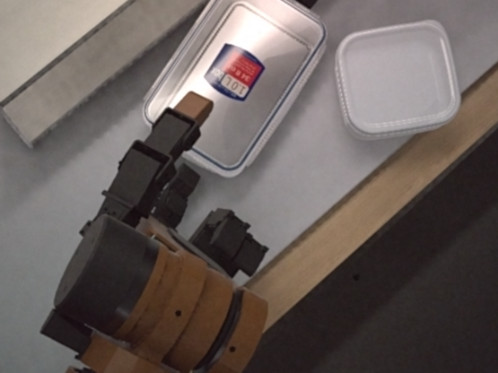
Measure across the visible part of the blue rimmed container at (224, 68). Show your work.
Actual size ≈ 13.0 cm
Endpoints: (183, 40), (287, 111)
Size in pixels = √((287 − 183)² + (111 − 40)²) = 126 px
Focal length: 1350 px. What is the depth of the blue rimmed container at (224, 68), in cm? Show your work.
Distance from the camera = focal length × actual size ÷ size in pixels = 1350 × 13.0 ÷ 126 = 139.3 cm
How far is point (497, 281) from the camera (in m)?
1.67
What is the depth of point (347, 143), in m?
1.46
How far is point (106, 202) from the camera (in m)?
1.16
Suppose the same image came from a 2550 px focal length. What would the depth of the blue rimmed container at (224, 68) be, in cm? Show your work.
Distance from the camera = focal length × actual size ÷ size in pixels = 2550 × 13.0 ÷ 126 = 263.1 cm
